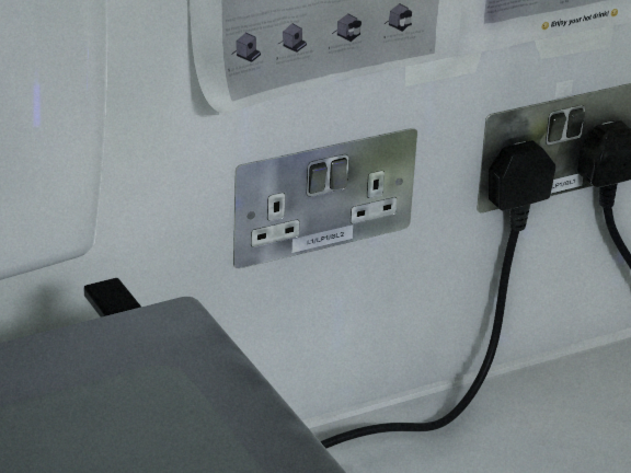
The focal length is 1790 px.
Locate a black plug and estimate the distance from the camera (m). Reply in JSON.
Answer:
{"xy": [523, 180], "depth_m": 1.352}

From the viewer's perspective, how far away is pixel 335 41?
123.1 centimetres

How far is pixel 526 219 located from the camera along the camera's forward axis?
1.379 metres

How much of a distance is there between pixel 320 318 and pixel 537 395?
0.689 feet

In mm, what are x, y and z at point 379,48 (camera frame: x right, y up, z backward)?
(45, 131, -1253)

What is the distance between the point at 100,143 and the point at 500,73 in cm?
38.3

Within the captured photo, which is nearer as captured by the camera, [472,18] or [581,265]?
[472,18]

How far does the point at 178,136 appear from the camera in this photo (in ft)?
3.979

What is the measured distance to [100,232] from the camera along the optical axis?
122.3 centimetres

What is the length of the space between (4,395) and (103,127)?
16.5cm

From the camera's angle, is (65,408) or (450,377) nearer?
(65,408)

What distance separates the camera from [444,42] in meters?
1.276

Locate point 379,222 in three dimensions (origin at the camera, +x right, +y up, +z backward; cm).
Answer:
(4.8, 1.0, -133.4)

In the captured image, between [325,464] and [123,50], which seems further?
[123,50]

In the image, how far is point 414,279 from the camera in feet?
4.535

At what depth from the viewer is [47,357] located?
1.042m

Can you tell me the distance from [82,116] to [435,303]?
1.507ft

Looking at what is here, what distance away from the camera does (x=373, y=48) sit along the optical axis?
125.0cm
